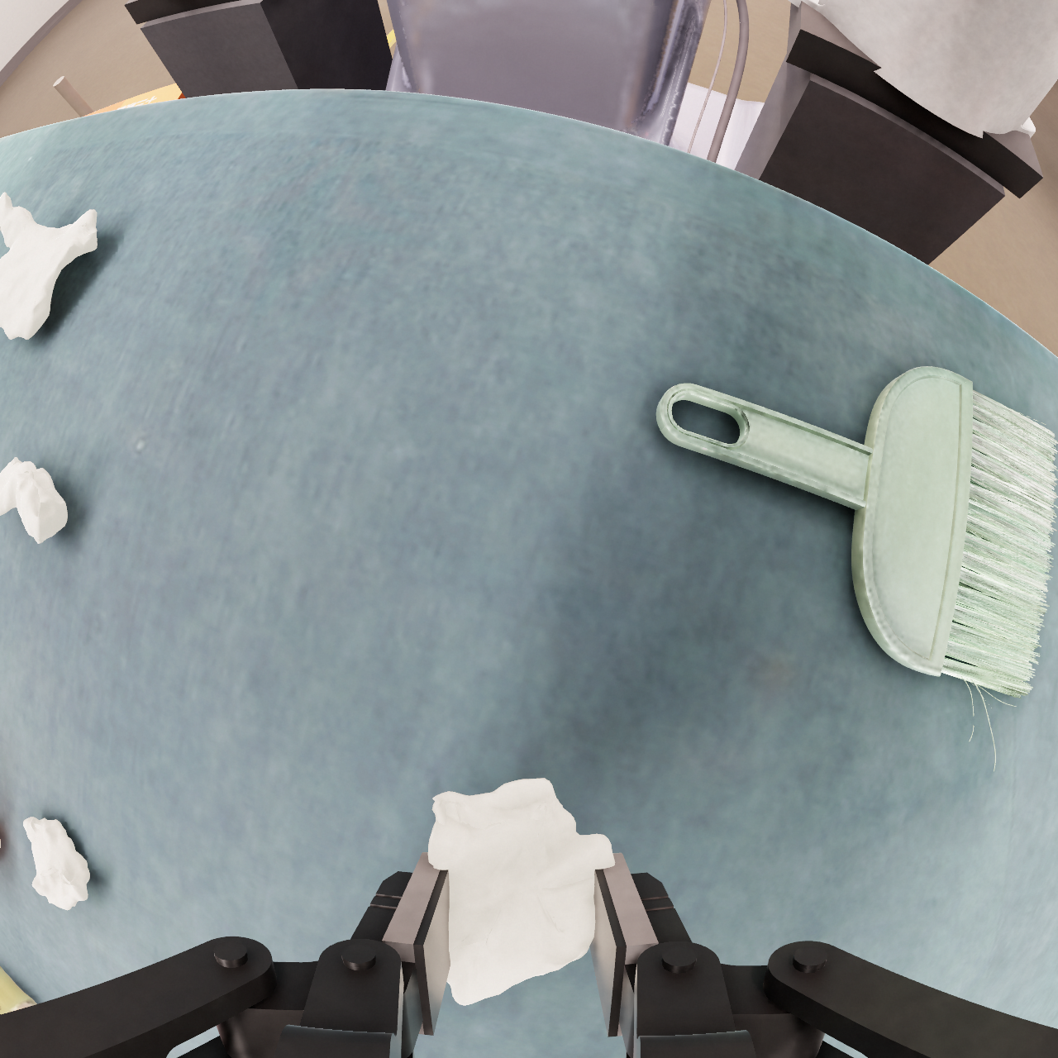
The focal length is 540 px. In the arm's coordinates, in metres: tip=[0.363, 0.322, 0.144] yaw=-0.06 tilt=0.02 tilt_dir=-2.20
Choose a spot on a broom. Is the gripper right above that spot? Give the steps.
Broom: pixel (901, 599)
Going straight down, the gripper lands at: (525, 798)
Offset right in the image ≈ 0.129 m
Offset up in the image ≈ 0.060 m
Image right, in the arm's axes = (cos(yaw), sin(yaw)) = (cos(-0.06), sin(-0.06)) = (0.998, -0.060)
Image up, in the arm's axes = (-sin(yaw), cos(yaw)) = (0.060, 0.998)
Move = offset right × image right + offset up × image up = 0.129 × (0.998, -0.060) + 0.060 × (0.060, 0.998) = (0.132, 0.052) m
Target = tip + move = (0.363, 0.322) + (0.132, 0.052) = (0.495, 0.374) m
Distance to move = √(0.132² + 0.052²) = 0.142 m
Lined up (within 0.02 m)? 0.142 ≥ 0.02, so no
